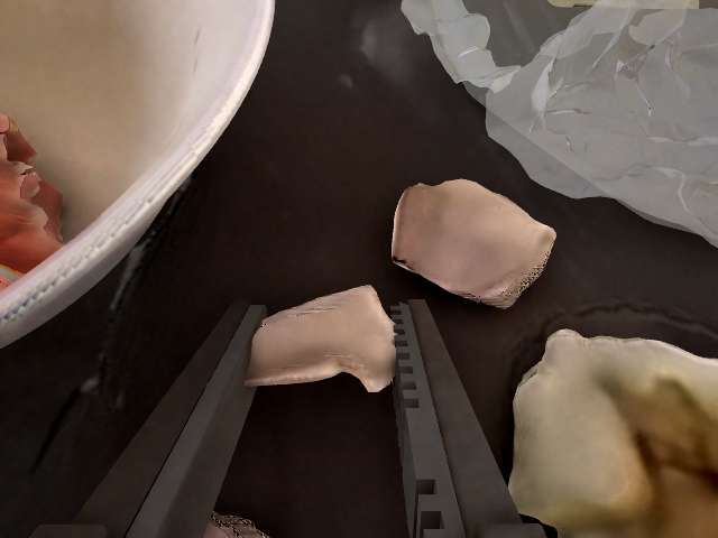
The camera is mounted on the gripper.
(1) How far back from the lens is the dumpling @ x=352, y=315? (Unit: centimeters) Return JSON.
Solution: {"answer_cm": 7.9}
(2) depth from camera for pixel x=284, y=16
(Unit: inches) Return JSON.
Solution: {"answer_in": 7.0}
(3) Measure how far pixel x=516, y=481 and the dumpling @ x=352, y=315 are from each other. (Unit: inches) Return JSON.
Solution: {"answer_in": 1.6}
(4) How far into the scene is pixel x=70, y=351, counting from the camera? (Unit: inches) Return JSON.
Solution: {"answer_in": 4.2}
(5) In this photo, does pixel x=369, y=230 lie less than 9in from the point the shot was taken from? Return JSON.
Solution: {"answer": true}
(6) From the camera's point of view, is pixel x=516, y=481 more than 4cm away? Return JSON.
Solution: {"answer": true}
